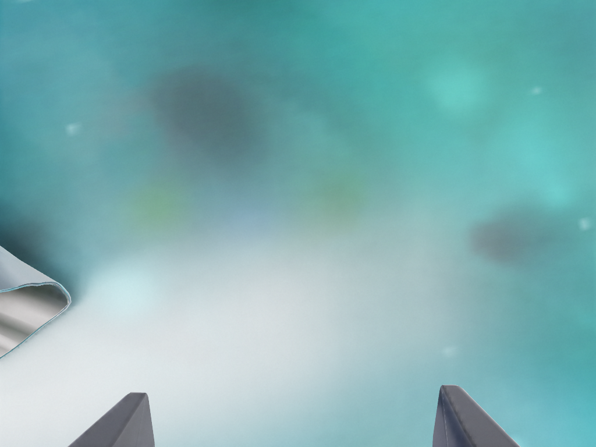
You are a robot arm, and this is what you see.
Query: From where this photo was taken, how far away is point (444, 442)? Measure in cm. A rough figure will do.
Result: Around 10 cm
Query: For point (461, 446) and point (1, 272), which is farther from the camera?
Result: Point (1, 272)
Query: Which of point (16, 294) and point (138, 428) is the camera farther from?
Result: Point (16, 294)
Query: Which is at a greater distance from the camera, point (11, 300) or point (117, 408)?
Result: Point (11, 300)
